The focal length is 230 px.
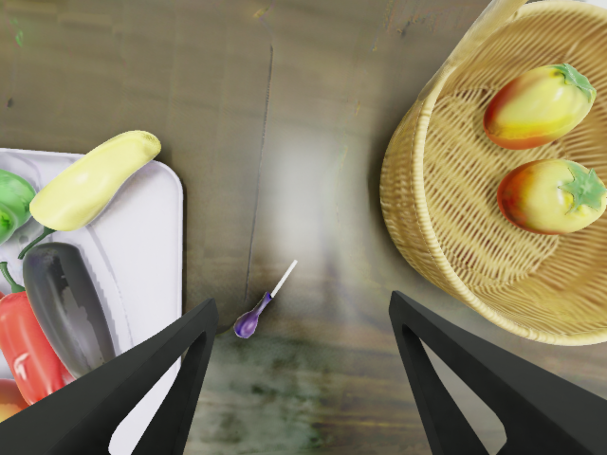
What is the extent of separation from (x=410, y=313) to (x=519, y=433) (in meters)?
0.04

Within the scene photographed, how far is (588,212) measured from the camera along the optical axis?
18.7cm

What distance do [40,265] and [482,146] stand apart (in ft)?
1.38

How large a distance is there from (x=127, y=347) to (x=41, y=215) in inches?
5.37

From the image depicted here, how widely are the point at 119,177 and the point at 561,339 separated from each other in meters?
0.37

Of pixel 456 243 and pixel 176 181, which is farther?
pixel 456 243

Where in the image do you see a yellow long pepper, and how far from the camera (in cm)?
(86, 200), 18.9 cm

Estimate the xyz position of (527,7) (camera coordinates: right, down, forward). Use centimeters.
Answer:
(15.9, -15.6, 16.1)

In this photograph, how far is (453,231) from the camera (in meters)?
0.24

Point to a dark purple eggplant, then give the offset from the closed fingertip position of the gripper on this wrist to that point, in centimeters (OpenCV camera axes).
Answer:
(75,328), offset (-18.7, 4.5, 7.5)

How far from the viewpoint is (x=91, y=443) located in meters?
0.05

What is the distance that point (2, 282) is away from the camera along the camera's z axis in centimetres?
21.0

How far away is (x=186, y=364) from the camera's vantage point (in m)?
0.09

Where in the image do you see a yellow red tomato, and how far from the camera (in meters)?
[572, 193], 0.185 meters

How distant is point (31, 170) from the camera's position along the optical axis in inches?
8.32

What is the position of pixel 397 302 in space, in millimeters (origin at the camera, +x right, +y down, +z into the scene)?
(42, 34, 102)

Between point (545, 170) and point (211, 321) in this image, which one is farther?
point (545, 170)

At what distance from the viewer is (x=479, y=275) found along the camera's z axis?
0.24 m

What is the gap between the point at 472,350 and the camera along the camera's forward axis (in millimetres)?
62

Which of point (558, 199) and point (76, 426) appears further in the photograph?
point (558, 199)
